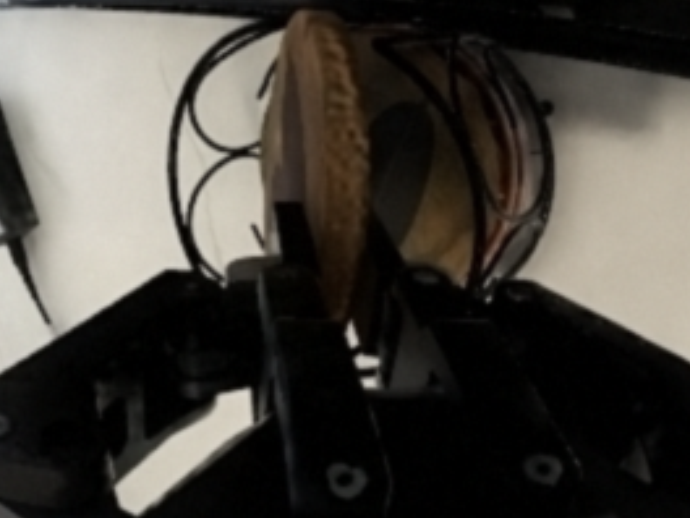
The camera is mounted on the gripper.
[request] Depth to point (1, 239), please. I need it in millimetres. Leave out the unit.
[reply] 469
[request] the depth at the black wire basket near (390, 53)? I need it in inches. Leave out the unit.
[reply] 6.7
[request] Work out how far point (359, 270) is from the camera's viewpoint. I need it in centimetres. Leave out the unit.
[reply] 15.1
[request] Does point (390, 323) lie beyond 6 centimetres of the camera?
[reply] yes
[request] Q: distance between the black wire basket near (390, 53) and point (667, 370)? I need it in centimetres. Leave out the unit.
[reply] 10.4
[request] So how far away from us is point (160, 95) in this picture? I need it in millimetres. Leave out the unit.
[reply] 354
